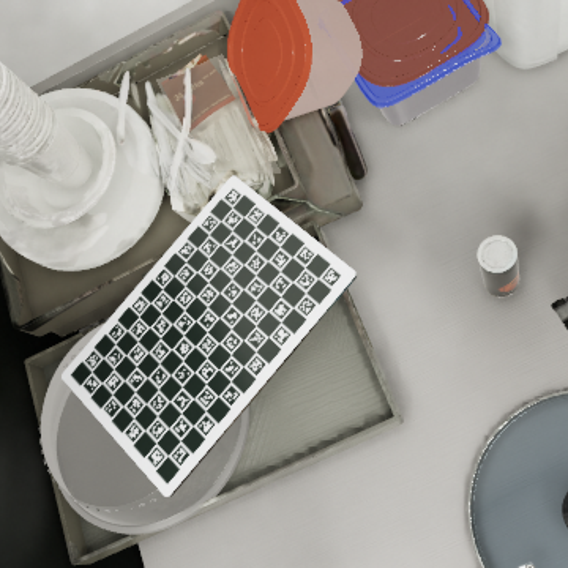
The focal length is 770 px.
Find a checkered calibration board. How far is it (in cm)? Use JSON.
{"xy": [239, 284], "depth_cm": 83.2}
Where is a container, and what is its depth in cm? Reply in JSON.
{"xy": [333, 76], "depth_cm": 86.2}
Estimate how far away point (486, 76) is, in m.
0.955
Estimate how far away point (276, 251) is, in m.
0.830
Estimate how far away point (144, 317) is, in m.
0.857
